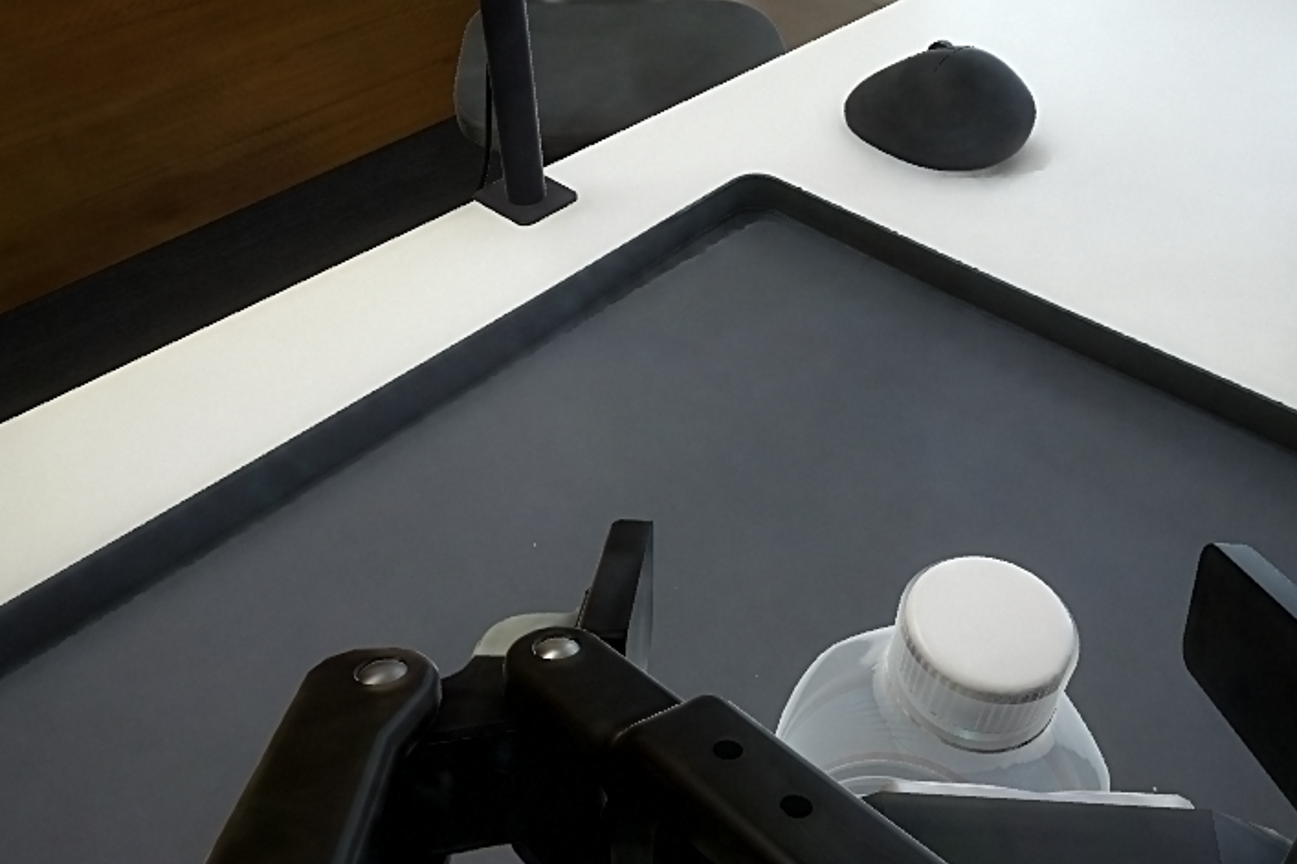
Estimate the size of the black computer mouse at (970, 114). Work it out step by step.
True size ≈ 12.0 cm
Opposite edges: (864, 79), (1030, 134)
Apparent size = √((1030 − 864)² + (134 − 79)²) = 175 px
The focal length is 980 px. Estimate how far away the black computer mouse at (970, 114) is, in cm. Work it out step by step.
Depth = focal length × true size / apparent size = 980 × 12.0 / 175 = 67.2 cm
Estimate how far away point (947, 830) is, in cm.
8.9
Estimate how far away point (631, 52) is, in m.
1.41
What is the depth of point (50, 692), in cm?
36.1
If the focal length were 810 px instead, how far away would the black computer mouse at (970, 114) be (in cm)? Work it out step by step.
Depth = focal length × true size / apparent size = 810 × 12.0 / 175 = 55.5 cm
